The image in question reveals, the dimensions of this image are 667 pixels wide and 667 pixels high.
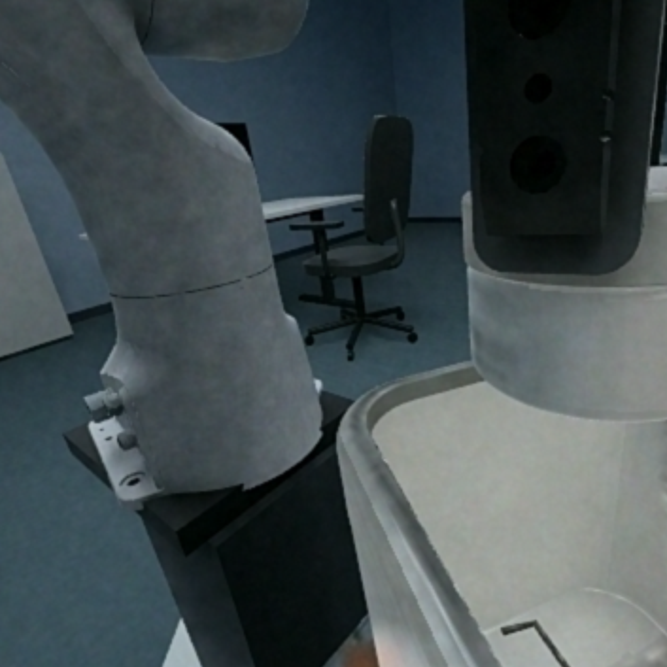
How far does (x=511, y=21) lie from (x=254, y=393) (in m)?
0.281

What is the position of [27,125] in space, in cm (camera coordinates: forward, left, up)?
(25.1, 16.0, 11.0)

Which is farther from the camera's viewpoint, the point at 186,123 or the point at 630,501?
the point at 186,123

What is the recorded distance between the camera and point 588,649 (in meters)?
0.183

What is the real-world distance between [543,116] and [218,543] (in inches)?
12.14

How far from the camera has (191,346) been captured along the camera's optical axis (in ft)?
0.937

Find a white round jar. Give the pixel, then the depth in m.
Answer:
[581, 361], 0.066 m

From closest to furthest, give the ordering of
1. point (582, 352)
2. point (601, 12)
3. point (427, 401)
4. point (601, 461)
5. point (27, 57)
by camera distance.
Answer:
point (601, 12) → point (582, 352) → point (427, 401) → point (601, 461) → point (27, 57)

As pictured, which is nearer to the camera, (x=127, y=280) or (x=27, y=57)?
(x=27, y=57)

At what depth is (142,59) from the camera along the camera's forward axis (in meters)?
0.235

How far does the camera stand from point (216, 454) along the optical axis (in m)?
0.305

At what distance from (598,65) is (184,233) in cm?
25.0

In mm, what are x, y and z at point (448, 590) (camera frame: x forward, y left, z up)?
(72, -20, -44)

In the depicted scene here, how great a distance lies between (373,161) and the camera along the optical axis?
1846 millimetres

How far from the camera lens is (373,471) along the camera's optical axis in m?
0.104

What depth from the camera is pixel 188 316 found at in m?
0.279

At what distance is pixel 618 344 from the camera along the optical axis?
6.2 centimetres
